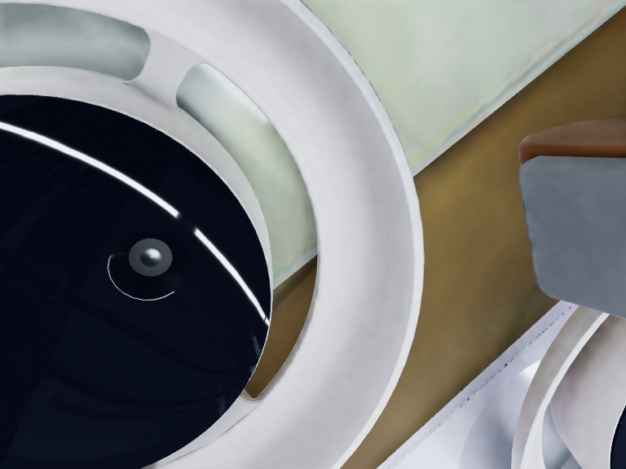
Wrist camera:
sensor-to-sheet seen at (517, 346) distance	18.7 cm
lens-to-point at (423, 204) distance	16.3 cm
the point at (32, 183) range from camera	9.8 cm
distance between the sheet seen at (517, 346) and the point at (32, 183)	15.0 cm
